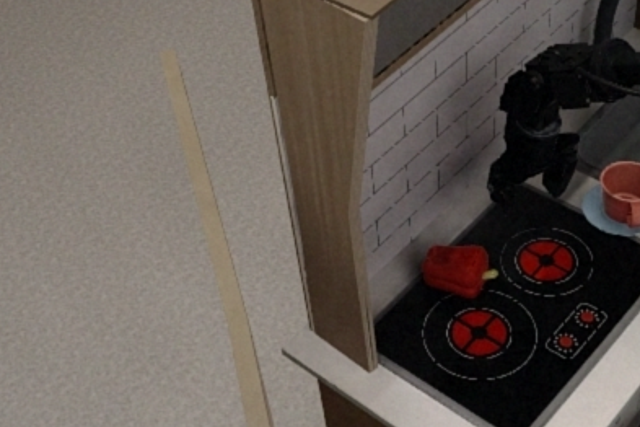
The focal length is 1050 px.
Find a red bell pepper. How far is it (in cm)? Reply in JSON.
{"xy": [451, 268], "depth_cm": 100.9}
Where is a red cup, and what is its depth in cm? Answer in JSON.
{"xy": [631, 183], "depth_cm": 108.8}
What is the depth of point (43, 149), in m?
2.134
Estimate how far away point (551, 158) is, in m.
1.014
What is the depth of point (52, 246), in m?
1.936
